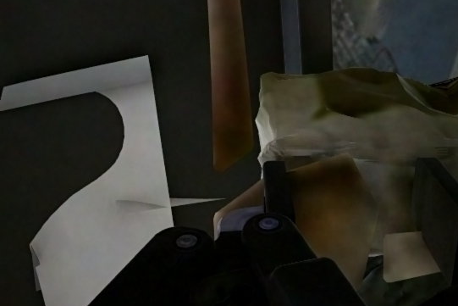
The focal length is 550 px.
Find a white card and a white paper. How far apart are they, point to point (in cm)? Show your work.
White card: pixel (70, 246), depth ≈ 31.2 cm
White paper: pixel (120, 208), depth ≈ 30.2 cm
Gap in the image plane ≈ 3.9 cm
Depth gap = 31.2 - 30.2 = 1.0 cm
Distance = sqrt(gap in the image plane^2 + depth gap^2) = sqrt(3.9^2 + 1.0^2) = 4.0 cm
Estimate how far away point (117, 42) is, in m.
0.270
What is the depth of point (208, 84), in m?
0.283
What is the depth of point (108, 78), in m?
0.272
